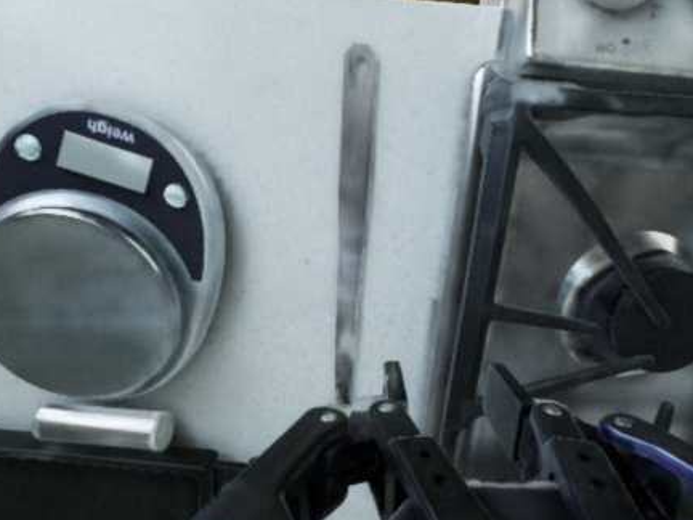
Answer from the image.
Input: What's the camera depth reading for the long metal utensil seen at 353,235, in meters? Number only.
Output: 0.274
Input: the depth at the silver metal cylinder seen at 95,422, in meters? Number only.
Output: 0.291
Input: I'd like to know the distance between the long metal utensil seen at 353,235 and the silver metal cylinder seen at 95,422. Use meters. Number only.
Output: 0.232
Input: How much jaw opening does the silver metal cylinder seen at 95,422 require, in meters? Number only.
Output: 0.027
